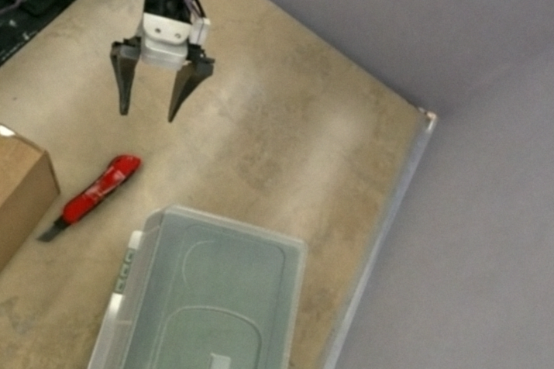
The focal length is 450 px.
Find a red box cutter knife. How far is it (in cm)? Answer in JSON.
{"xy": [72, 212], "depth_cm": 67.4}
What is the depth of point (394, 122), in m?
0.99
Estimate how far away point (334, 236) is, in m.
0.84
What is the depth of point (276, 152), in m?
0.86
